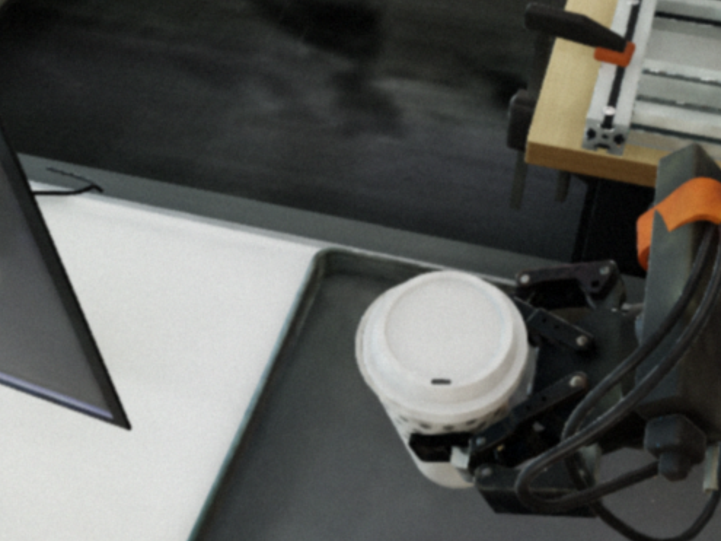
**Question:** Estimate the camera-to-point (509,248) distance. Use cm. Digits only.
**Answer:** 169.5

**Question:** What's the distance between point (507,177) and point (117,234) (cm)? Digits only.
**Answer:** 115.7

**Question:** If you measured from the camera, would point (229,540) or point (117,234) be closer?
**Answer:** point (229,540)

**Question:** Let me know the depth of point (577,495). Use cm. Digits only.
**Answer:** 32.5

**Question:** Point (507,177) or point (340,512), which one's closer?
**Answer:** point (340,512)

